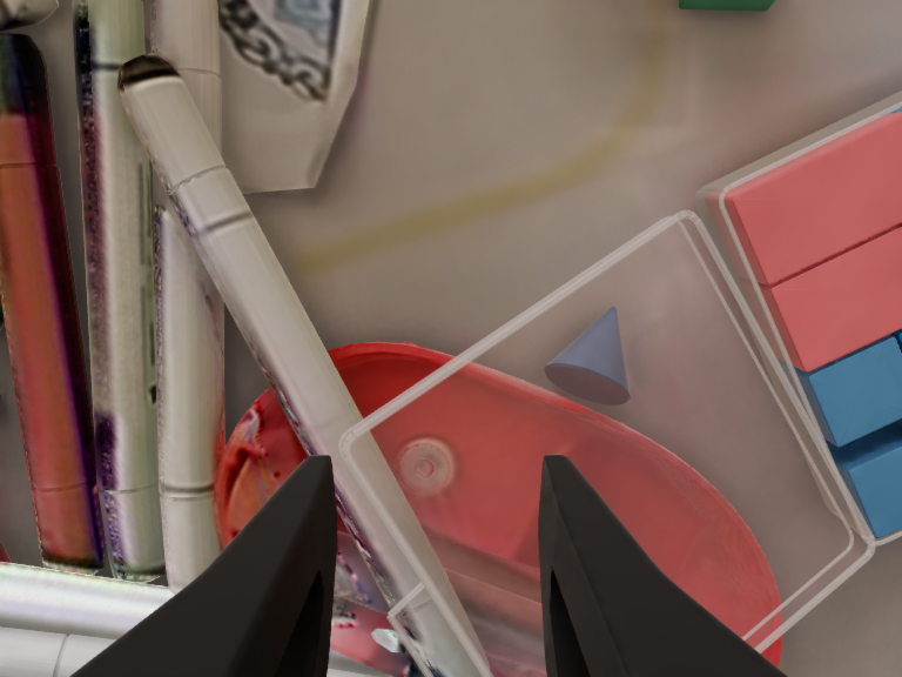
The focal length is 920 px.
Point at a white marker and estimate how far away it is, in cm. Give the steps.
Position in the image: (257, 317)
Endpoints: (224, 302), (283, 271)
Apparent span = √((283 - 224)² + (302 - 271)²) = 67 px
Actual span ≈ 1.4 cm
Depth = focal length × actual span / apparent span = 920 × 1.4 / 67 = 19.2 cm
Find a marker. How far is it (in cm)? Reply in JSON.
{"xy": [73, 525], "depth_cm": 20.4}
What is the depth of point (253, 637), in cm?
7.9
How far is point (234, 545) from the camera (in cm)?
9.3
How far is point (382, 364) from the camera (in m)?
0.204
